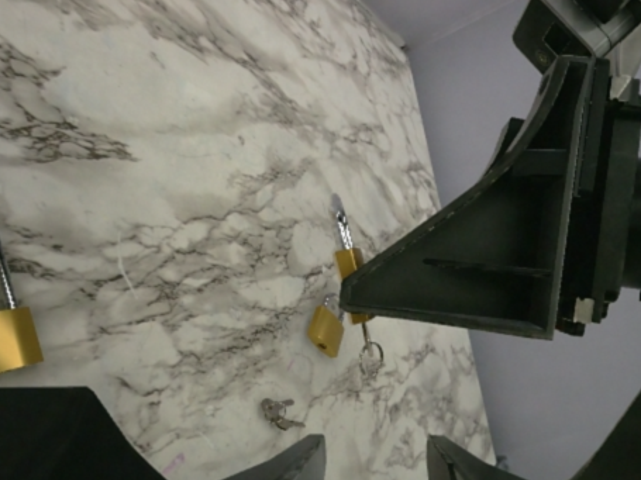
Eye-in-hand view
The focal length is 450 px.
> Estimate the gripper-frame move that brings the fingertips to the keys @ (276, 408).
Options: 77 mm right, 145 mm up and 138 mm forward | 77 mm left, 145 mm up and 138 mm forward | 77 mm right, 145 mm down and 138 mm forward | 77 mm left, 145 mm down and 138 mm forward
77 mm left, 145 mm down and 138 mm forward
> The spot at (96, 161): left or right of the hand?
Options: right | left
left
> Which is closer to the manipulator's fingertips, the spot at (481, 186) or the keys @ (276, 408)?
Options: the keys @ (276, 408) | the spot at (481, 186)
the spot at (481, 186)
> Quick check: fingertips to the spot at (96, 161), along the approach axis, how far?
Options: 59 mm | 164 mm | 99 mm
164 mm
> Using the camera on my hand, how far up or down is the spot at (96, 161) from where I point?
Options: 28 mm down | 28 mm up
28 mm up
